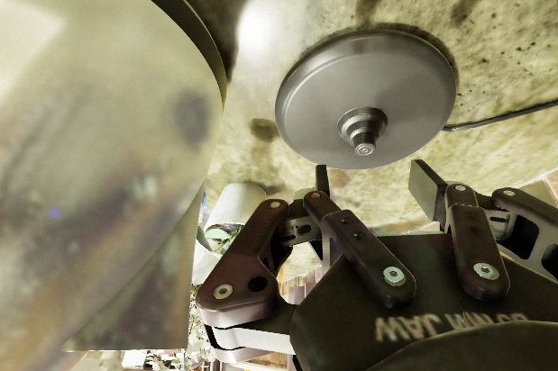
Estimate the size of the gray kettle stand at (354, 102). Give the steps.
Physical span ≈ 14.9 cm
Opposite edges: (277, 128), (452, 70)
Span in pixels = √((452 − 277)² + (128 − 70)²) = 184 px
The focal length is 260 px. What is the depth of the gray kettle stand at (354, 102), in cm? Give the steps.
Depth = focal length × physical span / span in pixels = 260 × 14.9 / 184 = 21.1 cm
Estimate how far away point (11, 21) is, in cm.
8.8
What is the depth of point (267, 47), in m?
0.189
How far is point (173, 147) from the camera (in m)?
0.126
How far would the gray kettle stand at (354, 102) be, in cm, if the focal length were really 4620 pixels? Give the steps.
Depth = focal length × physical span / span in pixels = 4620 × 14.9 / 184 = 374.1 cm
